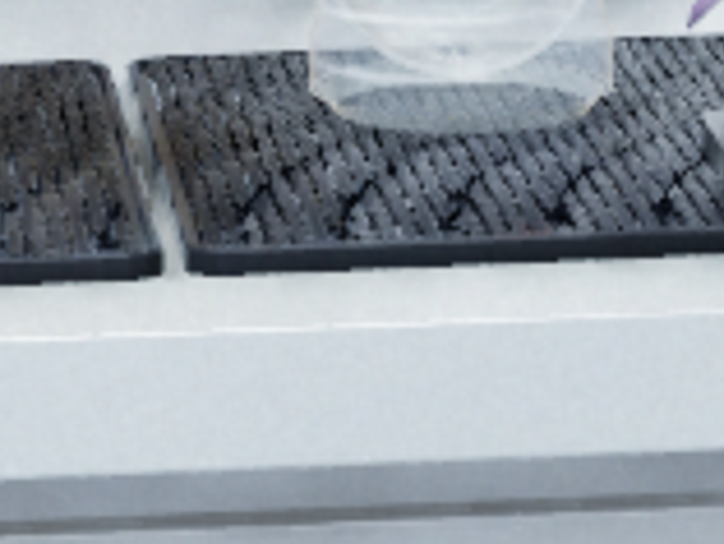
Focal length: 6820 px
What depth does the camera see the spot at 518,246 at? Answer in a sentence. The distance between the lens and the spot at 518,246 is 6.3 feet.
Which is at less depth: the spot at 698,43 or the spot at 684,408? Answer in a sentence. Of the two, the spot at 698,43 and the spot at 684,408, the one nearest the camera is the spot at 684,408.
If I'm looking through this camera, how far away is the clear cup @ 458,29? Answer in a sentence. The range from the camera to the clear cup @ 458,29 is 6.7 feet.
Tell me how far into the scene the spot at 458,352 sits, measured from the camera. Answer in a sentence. The spot at 458,352 lies at roughly 6.1 feet from the camera.
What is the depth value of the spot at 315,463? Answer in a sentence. The depth of the spot at 315,463 is 6.1 feet.
